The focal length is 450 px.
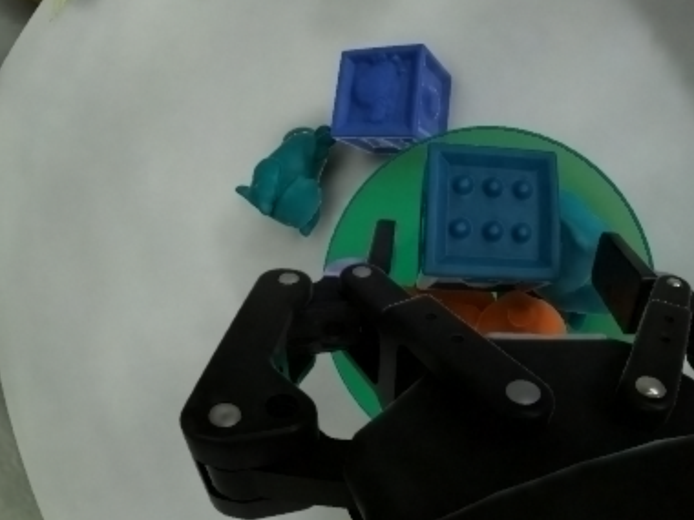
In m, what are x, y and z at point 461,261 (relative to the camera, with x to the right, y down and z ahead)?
(0.042, 0.001, 0.166)

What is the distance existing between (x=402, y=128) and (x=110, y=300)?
395mm

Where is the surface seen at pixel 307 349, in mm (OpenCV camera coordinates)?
(-11, 24, 119)

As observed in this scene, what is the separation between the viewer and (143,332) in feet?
1.420

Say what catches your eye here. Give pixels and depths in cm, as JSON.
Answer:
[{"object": "dark blue cube", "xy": [462, 238], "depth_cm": 16.9}, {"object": "teal toy", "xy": [283, 183], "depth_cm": 28.6}]

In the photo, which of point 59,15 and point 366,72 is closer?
point 366,72

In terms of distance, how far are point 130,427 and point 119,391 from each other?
43mm

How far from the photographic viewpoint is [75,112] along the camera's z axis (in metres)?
0.525

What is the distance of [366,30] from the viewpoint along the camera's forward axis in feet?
0.988

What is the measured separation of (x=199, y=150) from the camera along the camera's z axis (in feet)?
1.267

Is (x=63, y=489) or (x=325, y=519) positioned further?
(x=63, y=489)

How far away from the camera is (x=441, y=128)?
26.7 cm

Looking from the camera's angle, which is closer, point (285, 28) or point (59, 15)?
point (285, 28)

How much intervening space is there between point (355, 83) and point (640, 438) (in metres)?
0.231

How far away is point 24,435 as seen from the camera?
2.195 ft

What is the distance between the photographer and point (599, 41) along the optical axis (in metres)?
0.221

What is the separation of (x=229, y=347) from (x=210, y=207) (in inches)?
12.19

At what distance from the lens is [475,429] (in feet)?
0.235
